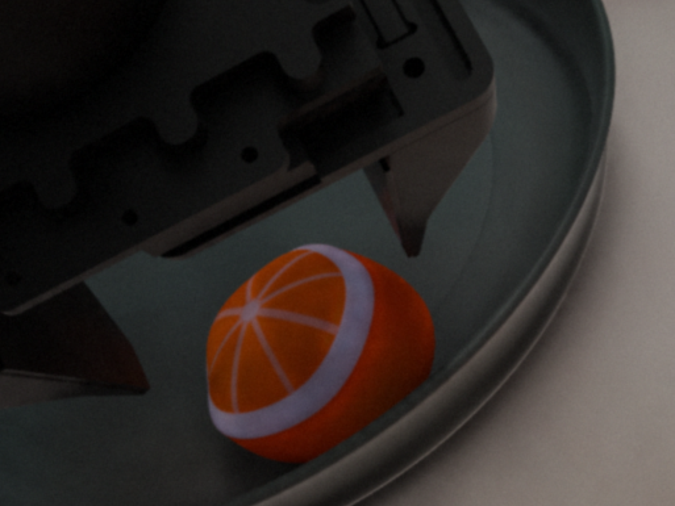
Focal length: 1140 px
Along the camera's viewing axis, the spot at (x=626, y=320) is 27.9 centimeters out.
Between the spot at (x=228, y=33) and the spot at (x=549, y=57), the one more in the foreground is the spot at (x=228, y=33).
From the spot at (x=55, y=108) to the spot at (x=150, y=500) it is 15.0 centimeters.
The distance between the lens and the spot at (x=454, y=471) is 26.9 centimeters.
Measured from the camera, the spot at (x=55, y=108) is 16.4 centimeters away.
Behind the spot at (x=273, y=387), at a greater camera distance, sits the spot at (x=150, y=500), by 3.8 centimeters.
